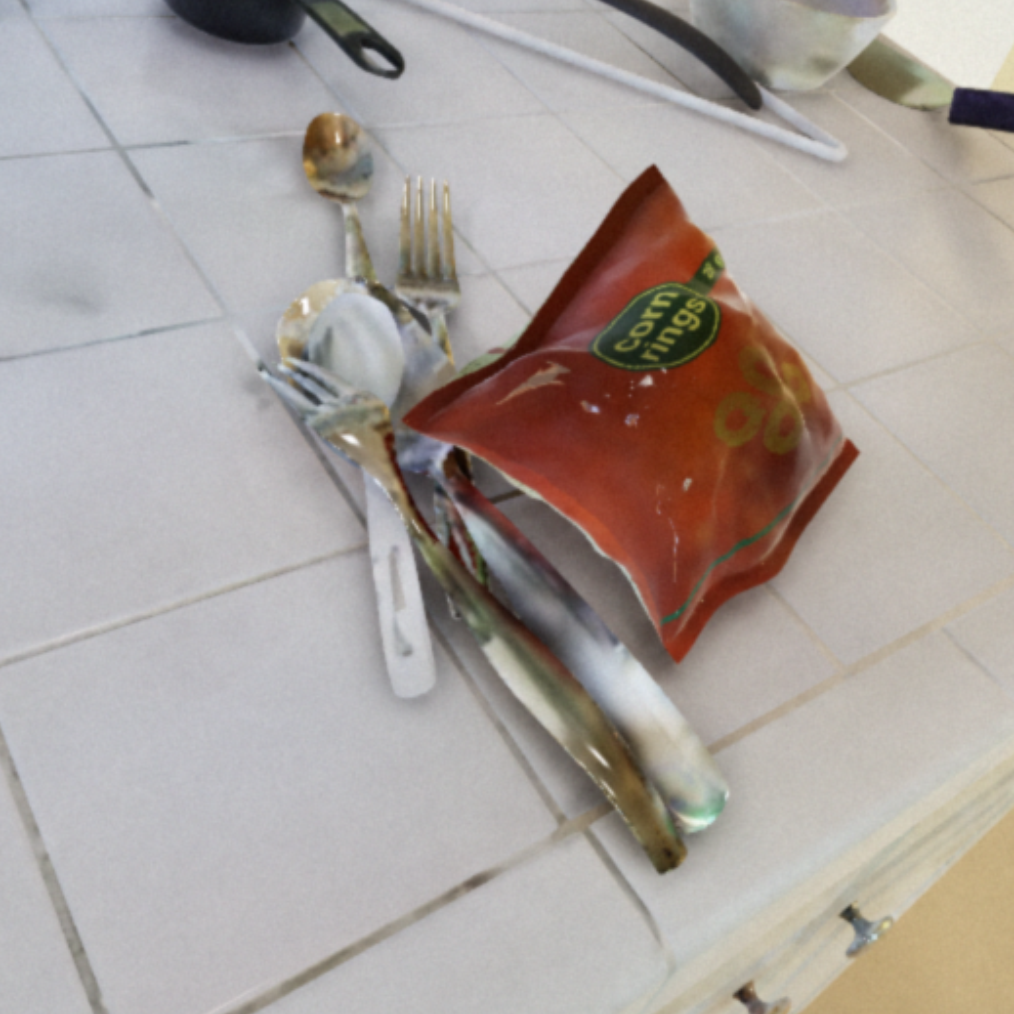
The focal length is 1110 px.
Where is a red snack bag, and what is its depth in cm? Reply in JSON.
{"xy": [694, 499], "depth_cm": 32.4}
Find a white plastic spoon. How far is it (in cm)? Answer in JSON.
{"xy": [385, 528], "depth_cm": 33.0}
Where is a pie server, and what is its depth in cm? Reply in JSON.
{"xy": [880, 59], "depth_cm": 77.4}
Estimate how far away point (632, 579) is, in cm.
34.3
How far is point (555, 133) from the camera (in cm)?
56.7
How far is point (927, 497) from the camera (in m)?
0.431
